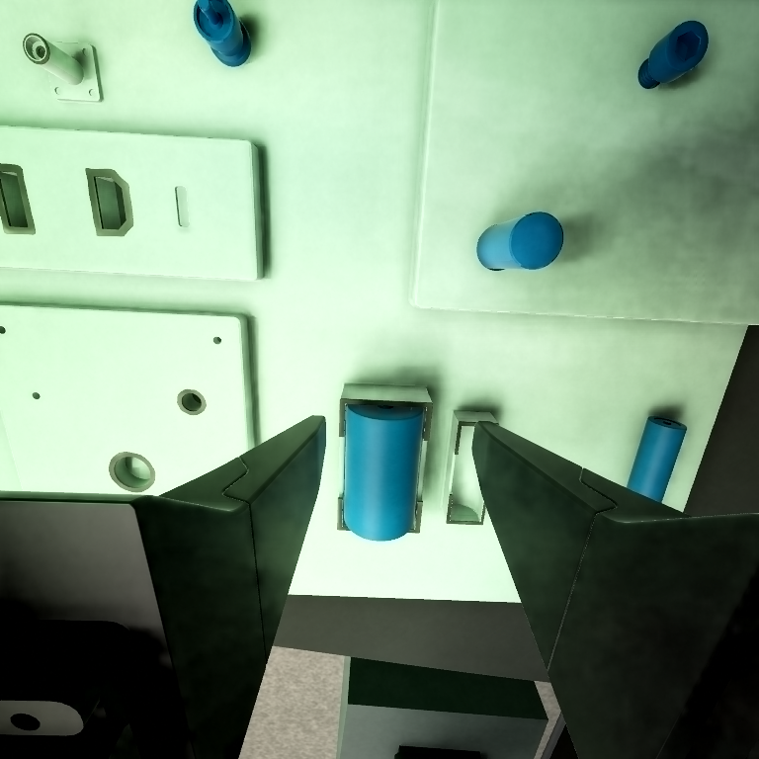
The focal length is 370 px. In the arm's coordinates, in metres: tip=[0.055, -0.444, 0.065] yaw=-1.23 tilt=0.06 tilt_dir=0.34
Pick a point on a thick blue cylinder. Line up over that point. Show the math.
Thick blue cylinder: pixel (376, 447)
Going straight down, the gripper lands at: (391, 374)
Gap right in the picture ≈ -0.006 m
Gap up in the picture ≈ -0.021 m
Picture right, in the arm's axes = (cos(yaw), sin(yaw)) = (cos(-1.23), sin(-1.23)) = (0.334, -0.942)
Picture up, in the arm's axes = (-sin(yaw), cos(yaw)) = (0.942, 0.334)
Move = gap right * picture right + gap up * picture up = -0.006 * (0.334, -0.942) + (-0.021) * (0.942, 0.334) = (-0.022, -0.001) m
New position = tip + move = (0.055, -0.444) + (-0.022, -0.001) = (0.033, -0.445) m
Distance to move = sqrt((-0.022)^2 + (-0.001)^2) = 0.022 m
Lined up before the move (within 0.02 m)? 0.022 >= 0.02, so no
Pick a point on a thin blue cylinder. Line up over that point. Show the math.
Thin blue cylinder: pixel (656, 472)
Going straight down, the gripper lands at: (391, 374)
Gap right in the picture ≈ 0.125 m
Gap up in the picture ≈ -0.040 m
Picture right, in the arm's axes = (cos(yaw), sin(yaw)) = (cos(-1.23), sin(-1.23)) = (0.334, -0.942)
Picture up, in the arm's axes = (-sin(yaw), cos(yaw)) = (0.942, 0.334)
Move = gap right * picture right + gap up * picture up = 0.125 * (0.334, -0.942) + (-0.040) * (0.942, 0.334) = (0.004, -0.131) m
New position = tip + move = (0.055, -0.444) + (0.004, -0.131) = (0.059, -0.575) m
Distance to move = sqrt(0.004^2 + (-0.131)^2) = 0.131 m
Lined up before the move (within 0.02 m)? 0.131 >= 0.02, so no
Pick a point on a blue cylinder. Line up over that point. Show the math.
Blue cylinder: pixel (546, 239)
Going straight down, the gripper lands at: (391, 374)
Gap right in the picture ≈ 0.041 m
Gap up in the picture ≈ 0.056 m
Picture right, in the arm's axes = (cos(yaw), sin(yaw)) = (cos(-1.23), sin(-1.23)) = (0.334, -0.942)
Picture up, in the arm's axes = (-sin(yaw), cos(yaw)) = (0.942, 0.334)
Move = gap right * picture right + gap up * picture up = 0.041 * (0.334, -0.942) + 0.056 * (0.942, 0.334) = (0.066, -0.020) m
New position = tip + move = (0.055, -0.444) + (0.066, -0.020) = (0.121, -0.464) m
Distance to move = sqrt(0.066^2 + (-0.020)^2) = 0.069 m
Lined up before the move (within 0.02 m)? 0.069 >= 0.02, so no
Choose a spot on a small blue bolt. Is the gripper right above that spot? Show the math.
Small blue bolt: pixel (690, 36)
Going straight down, the gripper lands at: (391, 374)
Gap right in the picture ≈ 0.085 m
Gap up in the picture ≈ 0.116 m
Picture right, in the arm's axes = (cos(yaw), sin(yaw)) = (cos(-1.23), sin(-1.23)) = (0.334, -0.942)
Picture up, in the arm's axes = (-sin(yaw), cos(yaw)) = (0.942, 0.334)
Move = gap right * picture right + gap up * picture up = 0.085 * (0.334, -0.942) + 0.116 * (0.942, 0.334) = (0.138, -0.041) m
New position = tip + move = (0.055, -0.444) + (0.138, -0.041) = (0.193, -0.485) m
Distance to move = sqrt(0.138^2 + (-0.041)^2) = 0.144 m
Lined up (within 0.02 m)? 0.144 >= 0.02, so no
